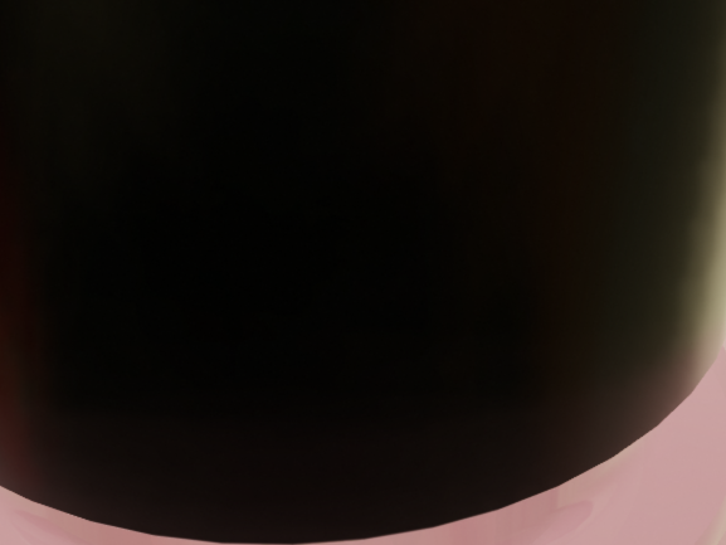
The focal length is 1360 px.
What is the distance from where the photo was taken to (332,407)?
3.0 centimetres

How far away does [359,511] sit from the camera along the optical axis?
3.1cm

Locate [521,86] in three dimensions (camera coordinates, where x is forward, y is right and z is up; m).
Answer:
(0.027, 0.003, 0.004)

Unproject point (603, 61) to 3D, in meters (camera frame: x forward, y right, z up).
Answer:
(0.027, 0.005, 0.004)

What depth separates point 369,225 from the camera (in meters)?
0.03

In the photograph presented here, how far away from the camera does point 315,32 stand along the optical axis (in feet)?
0.08

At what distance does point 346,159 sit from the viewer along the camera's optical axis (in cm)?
2.6

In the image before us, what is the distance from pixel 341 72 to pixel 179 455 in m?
0.01

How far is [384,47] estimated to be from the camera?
25 mm

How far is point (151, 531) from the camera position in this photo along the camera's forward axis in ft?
0.10

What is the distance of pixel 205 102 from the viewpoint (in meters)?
0.03

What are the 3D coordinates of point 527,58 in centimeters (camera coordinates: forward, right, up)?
(2.6, 0.3, 0.4)

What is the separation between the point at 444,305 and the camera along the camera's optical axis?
0.03 m
